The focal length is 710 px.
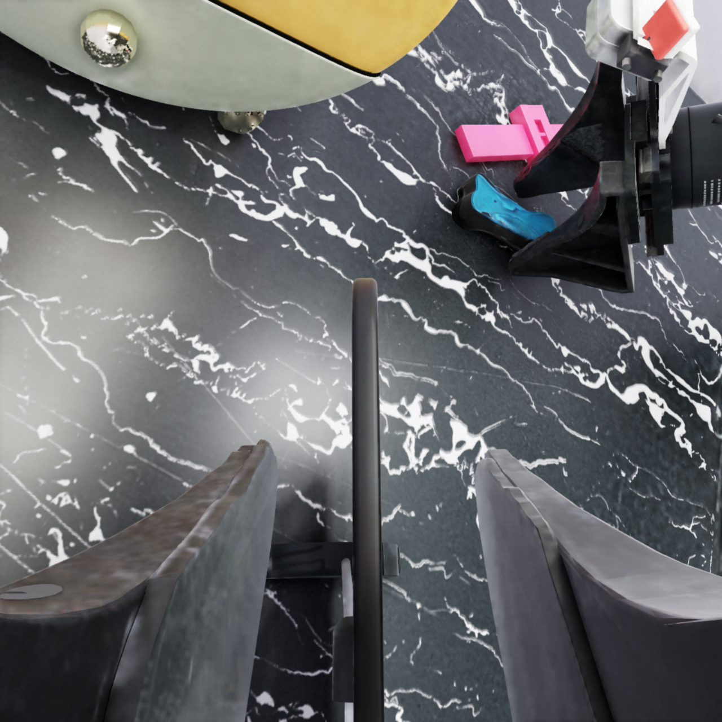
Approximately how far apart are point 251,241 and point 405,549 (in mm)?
186

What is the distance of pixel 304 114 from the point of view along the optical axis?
43.7cm

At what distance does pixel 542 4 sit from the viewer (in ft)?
2.041

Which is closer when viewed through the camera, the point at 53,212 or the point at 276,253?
the point at 53,212

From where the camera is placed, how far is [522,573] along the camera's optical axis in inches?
4.24

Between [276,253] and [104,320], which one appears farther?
[276,253]

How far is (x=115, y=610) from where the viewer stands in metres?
0.070

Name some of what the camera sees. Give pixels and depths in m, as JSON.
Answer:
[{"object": "whiteboard", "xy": [370, 605], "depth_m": 0.137}]

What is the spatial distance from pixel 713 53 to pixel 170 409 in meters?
0.677

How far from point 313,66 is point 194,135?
3.70 inches

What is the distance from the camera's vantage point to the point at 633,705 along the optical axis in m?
0.070

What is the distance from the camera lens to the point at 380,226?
44.4 cm

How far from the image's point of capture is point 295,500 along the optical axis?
35.9 centimetres

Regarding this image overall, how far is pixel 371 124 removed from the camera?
1.526 feet

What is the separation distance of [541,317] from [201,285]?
24.9 cm

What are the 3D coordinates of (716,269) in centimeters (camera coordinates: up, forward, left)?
(8.3, 65.0, -32.4)

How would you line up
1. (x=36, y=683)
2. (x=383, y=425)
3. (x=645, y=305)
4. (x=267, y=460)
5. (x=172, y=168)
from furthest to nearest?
(x=645, y=305)
(x=383, y=425)
(x=172, y=168)
(x=267, y=460)
(x=36, y=683)

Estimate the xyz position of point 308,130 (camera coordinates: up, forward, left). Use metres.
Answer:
(0.140, 0.435, 0.032)
